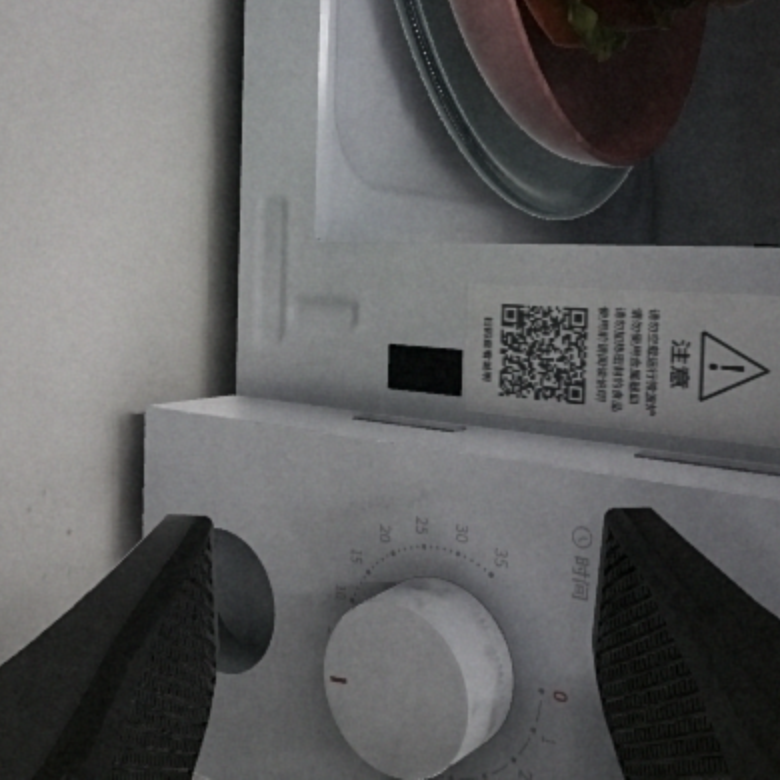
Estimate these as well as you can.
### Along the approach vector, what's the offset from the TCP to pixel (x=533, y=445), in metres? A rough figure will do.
0.10 m in the pointing direction.

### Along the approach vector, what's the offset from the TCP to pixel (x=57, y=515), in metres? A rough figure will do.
0.13 m in the pointing direction.

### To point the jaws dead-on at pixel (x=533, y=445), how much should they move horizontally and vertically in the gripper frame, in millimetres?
It's 28 mm right and 31 mm down.

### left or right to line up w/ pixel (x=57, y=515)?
Left, no doubt.

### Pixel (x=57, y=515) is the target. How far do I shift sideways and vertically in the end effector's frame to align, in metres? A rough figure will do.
Shift 0.09 m left and 0.07 m down.

